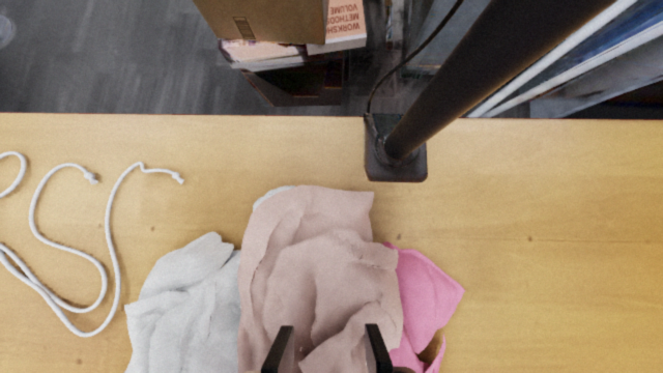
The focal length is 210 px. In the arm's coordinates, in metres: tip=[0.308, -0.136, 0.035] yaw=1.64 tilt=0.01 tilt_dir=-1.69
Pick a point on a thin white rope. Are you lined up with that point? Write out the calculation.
Thin white rope: at (38, 284)
Spot straight below the gripper: (330, 306)
Error right in the picture ~ -0.337 m
Error up in the picture ~ -0.009 m (measured parallel to the ground, though from here the point appears above the landing spot)
Picture right, in the arm's axes = (cos(yaw), sin(yaw)) = (cos(1.64), sin(1.64)) = (-0.069, 0.998)
Picture up, in the arm's axes = (-sin(yaw), cos(yaw)) = (-0.998, -0.069)
Move = error right * picture right + error up * picture up = -0.337 * (-0.069, 0.998) + (-0.009) * (-0.998, -0.069) = (0.032, -0.336) m
New position = tip + move = (0.308, -0.136) + (0.032, -0.336) = (0.340, -0.472) m
Distance to move = sqrt(0.032**2 + (-0.336)**2) = 0.338 m
Lined up (within 0.02 m)? 0.338 >= 0.02, so no
